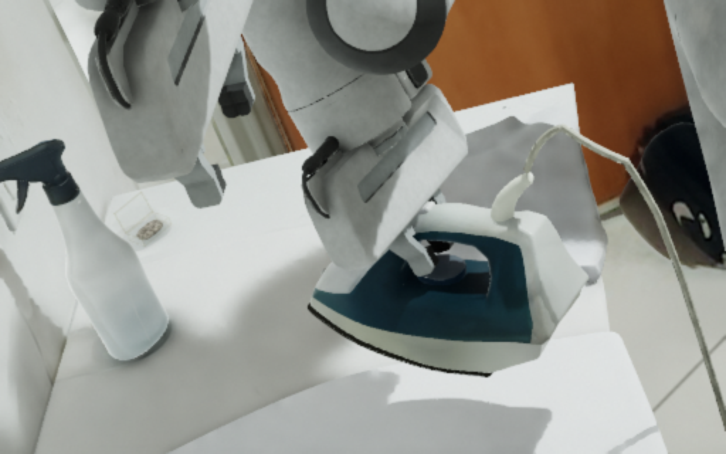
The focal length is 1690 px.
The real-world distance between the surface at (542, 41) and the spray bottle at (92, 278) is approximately 1.43 m.
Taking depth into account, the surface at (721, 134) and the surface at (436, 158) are 0.34 m apart.
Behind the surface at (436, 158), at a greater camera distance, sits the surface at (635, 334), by 1.49 m.
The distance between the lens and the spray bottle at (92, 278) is 1.63 m.
